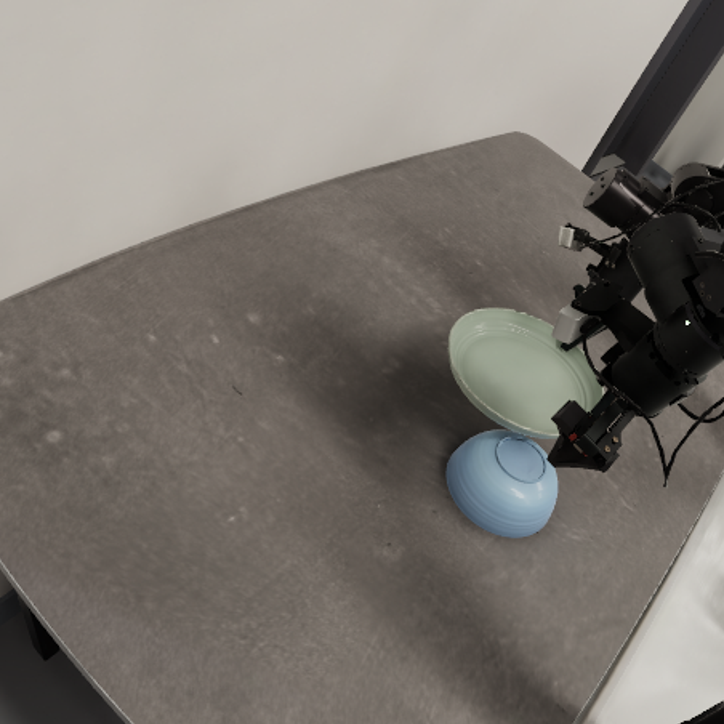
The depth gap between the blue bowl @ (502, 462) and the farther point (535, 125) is 34 inches.
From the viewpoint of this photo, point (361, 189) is 46 inches away.
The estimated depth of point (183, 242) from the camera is 37 inches.
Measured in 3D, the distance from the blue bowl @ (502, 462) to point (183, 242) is 20 inches.
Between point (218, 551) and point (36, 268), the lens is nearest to point (218, 551).
